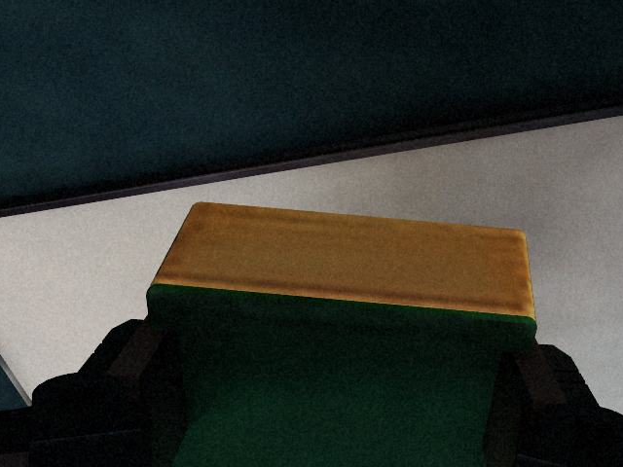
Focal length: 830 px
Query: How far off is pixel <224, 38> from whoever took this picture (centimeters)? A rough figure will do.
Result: ~22 cm
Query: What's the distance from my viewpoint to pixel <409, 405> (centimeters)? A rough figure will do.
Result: ~14 cm
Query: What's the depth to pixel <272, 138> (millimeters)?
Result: ~236 mm
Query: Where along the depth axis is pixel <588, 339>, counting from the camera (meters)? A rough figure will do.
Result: ~0.27 m
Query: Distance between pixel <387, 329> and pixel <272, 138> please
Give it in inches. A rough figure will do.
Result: ~5 in
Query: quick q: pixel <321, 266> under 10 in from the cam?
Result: yes
